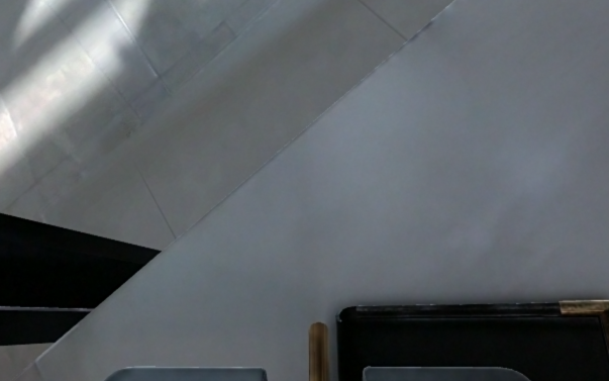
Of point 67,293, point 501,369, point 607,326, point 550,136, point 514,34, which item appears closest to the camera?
point 501,369

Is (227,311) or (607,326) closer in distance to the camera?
(607,326)

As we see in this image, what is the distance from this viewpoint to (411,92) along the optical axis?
11.63 inches

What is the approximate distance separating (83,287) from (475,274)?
34.3cm

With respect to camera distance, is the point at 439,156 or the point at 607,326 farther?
the point at 439,156

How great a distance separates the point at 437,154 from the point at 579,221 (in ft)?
0.30

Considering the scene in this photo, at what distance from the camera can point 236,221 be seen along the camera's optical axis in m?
0.32

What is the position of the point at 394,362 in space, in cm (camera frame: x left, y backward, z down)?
(-5.5, -24.3, 10.4)

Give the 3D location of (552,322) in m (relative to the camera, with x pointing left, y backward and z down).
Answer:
(-0.138, -0.222, 0.073)

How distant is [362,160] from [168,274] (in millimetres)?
177

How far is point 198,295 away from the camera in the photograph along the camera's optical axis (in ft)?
1.01

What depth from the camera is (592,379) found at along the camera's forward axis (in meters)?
0.21

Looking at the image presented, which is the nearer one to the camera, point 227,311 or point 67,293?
point 227,311

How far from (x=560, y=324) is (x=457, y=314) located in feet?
0.17

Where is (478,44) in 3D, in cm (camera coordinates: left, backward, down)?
(-12.5, -28.8, -10.4)

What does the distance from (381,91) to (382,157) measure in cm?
5.3

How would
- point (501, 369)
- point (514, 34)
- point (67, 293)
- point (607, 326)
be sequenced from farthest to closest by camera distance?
point (67, 293)
point (514, 34)
point (607, 326)
point (501, 369)

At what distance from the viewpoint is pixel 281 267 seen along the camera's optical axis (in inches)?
11.45

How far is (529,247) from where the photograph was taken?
0.24m

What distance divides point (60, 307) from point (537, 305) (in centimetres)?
36.0

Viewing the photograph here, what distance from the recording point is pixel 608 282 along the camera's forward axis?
0.22m

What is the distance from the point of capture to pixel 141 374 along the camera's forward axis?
1.89 inches

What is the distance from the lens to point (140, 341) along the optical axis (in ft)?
1.03
